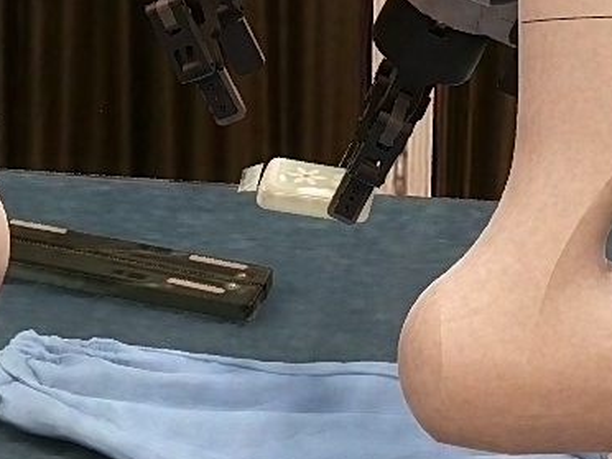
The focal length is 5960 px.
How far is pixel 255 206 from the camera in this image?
4410 millimetres

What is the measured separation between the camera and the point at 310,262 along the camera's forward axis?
4.329m

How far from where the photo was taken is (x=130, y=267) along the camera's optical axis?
14.054ft

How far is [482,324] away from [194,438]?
68.4 cm

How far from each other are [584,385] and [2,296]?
3.138ft

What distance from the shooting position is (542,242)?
3.401 metres

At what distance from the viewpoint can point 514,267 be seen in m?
3.404

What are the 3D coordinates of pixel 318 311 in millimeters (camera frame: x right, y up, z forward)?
(9, -59, 4259)

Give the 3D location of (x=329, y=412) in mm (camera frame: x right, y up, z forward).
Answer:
(16, -126, 4110)

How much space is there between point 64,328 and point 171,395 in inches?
6.32

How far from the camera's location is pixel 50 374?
13.455 feet

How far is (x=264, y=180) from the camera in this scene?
411.4 centimetres

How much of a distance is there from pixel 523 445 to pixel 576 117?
0.191 m

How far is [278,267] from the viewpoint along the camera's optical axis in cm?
432.2
